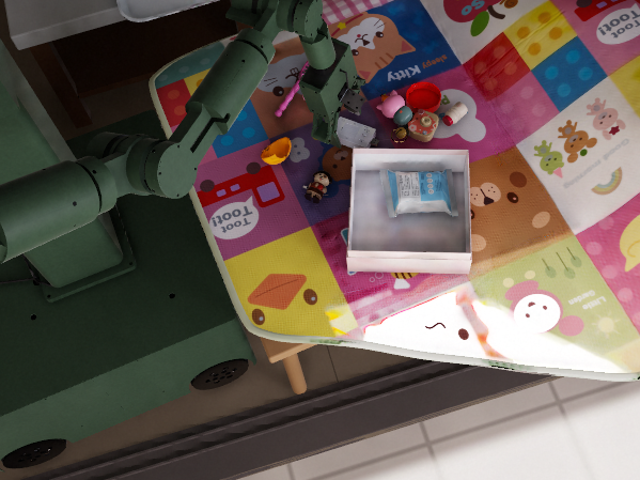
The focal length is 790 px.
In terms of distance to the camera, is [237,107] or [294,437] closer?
[237,107]

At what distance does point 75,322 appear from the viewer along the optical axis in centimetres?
149.6

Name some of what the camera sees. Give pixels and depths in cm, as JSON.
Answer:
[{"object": "orange plastic toy shell", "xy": [277, 150], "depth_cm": 142.0}, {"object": "pink toy piglet", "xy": [396, 107], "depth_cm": 141.0}]

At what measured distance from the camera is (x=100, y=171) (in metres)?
0.91

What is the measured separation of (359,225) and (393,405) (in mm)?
529

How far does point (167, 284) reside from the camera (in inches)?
59.77

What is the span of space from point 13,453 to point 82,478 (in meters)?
0.16

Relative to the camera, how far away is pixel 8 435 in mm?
1500

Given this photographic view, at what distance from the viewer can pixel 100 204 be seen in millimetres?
916

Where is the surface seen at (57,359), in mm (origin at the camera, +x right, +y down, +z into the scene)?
(-484, 221, 1464)

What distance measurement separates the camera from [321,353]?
176.4 cm

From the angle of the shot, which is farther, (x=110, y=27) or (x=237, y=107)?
(x=110, y=27)

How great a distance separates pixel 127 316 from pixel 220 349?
0.633ft

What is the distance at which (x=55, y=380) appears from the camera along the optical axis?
4.743 ft

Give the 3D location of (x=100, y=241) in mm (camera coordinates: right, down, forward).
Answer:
(-400, 2, 1447)

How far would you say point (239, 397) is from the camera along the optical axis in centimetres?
173.2

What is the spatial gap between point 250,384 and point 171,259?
1.218 ft

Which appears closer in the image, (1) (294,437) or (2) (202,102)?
(2) (202,102)
